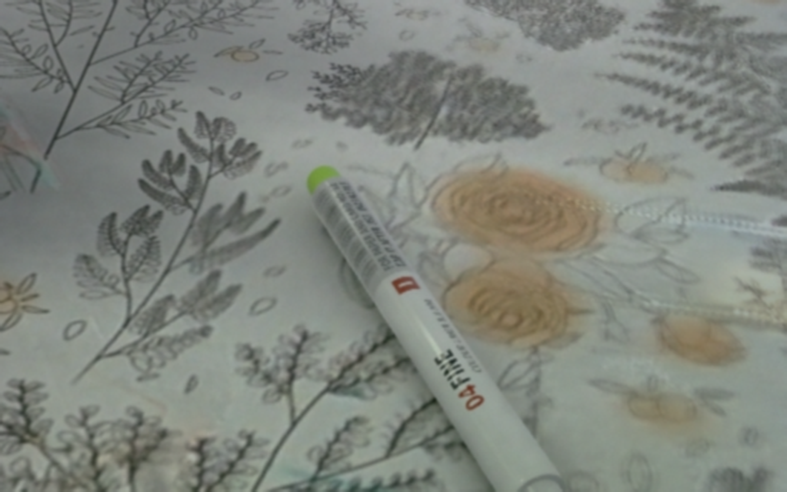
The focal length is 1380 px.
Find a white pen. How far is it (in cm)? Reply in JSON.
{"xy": [340, 205], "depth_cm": 29.4}
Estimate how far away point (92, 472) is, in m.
0.23
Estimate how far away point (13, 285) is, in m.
0.27
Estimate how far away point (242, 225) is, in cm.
30.1
